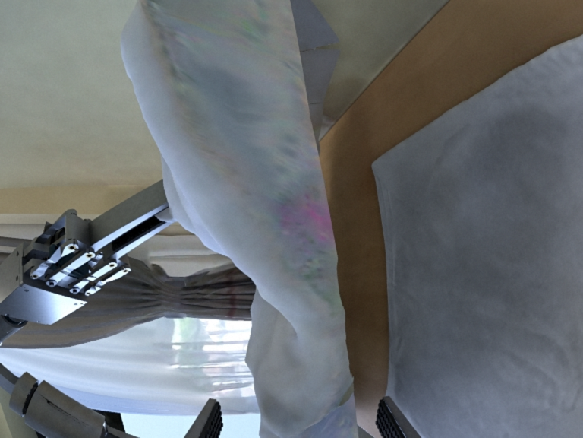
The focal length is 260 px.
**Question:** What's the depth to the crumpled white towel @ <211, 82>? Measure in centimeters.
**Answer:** approximately 8.1cm

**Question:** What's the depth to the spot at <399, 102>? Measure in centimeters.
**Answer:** approximately 29.7cm

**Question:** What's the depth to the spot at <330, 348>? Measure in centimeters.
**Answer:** approximately 9.2cm

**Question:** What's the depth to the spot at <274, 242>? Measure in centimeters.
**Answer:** approximately 8.2cm

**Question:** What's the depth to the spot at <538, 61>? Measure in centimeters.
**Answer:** approximately 11.0cm

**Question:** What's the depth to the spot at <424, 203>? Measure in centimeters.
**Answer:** approximately 25.3cm

